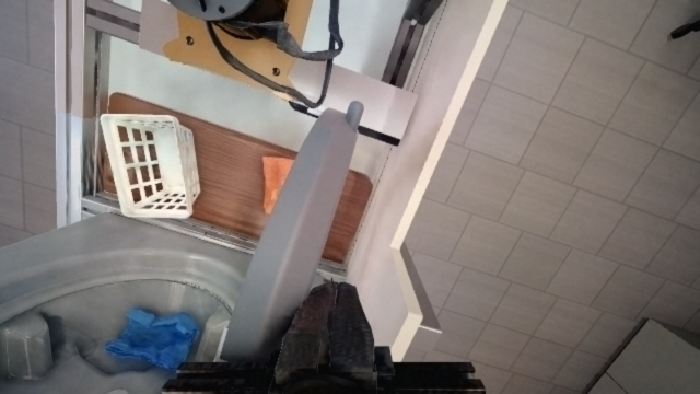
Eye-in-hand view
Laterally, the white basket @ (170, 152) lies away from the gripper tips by 28.7 cm left.
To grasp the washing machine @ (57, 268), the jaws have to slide left.
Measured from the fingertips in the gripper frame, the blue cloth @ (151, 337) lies 27.1 cm left, 18.6 cm down and 19.1 cm forward.
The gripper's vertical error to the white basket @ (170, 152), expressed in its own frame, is 6.5 cm up.
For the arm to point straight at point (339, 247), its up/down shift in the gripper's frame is 10.5 cm down.
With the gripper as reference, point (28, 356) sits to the left.
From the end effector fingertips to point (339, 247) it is 33.1 cm.
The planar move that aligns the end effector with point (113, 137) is 32.4 cm left and 8.8 cm up.
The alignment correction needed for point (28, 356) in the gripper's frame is 32.7 cm left and 13.8 cm down.
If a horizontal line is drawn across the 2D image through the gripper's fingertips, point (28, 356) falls below it.
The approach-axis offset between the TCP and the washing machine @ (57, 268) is 15.3 cm.
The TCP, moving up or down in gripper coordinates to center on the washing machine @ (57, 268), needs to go 6.1 cm down.
